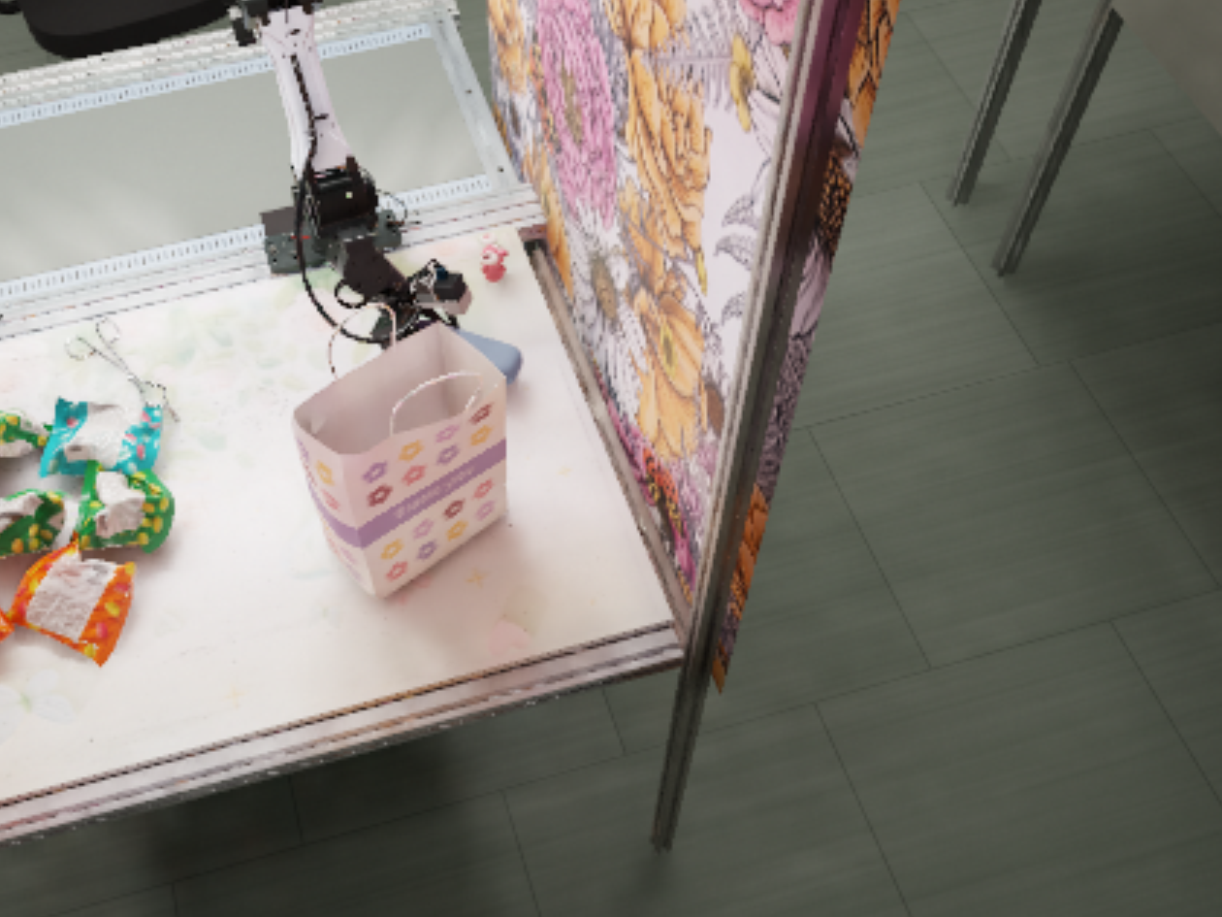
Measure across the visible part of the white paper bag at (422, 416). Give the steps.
Actual size ~ 25.3 cm
Edge pixels: (311, 496), (494, 366)
Size in the image = sqrt((494 - 311)**2 + (496 - 366)**2) = 224 px
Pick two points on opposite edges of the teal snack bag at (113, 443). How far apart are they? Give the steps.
Actual size ~ 15.0 cm
Edge pixels: (50, 438), (159, 447)
Size in the image = sqrt((159 - 50)**2 + (447 - 438)**2) = 109 px
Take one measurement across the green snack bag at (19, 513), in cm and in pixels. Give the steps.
Actual size ~ 7.6 cm
Edge pixels: (15, 492), (28, 552)
Size in the image = sqrt((28 - 15)**2 + (552 - 492)**2) = 61 px
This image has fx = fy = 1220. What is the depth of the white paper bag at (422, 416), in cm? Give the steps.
Distance = focal length * actual size / size in the image = 1220 * 25.3 / 224 = 137.8 cm
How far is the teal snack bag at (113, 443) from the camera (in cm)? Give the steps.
Distance = focal length * actual size / size in the image = 1220 * 15.0 / 109 = 167.9 cm
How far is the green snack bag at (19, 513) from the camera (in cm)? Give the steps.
Distance = focal length * actual size / size in the image = 1220 * 7.6 / 61 = 152.0 cm
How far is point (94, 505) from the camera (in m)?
1.534
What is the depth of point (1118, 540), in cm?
239.8
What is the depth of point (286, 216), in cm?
183.4
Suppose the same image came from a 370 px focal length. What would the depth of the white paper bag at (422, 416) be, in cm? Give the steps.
Distance = focal length * actual size / size in the image = 370 * 25.3 / 224 = 41.8 cm
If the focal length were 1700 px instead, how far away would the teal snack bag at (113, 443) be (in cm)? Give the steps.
Distance = focal length * actual size / size in the image = 1700 * 15.0 / 109 = 233.9 cm
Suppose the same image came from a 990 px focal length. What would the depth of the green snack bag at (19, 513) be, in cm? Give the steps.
Distance = focal length * actual size / size in the image = 990 * 7.6 / 61 = 123.3 cm
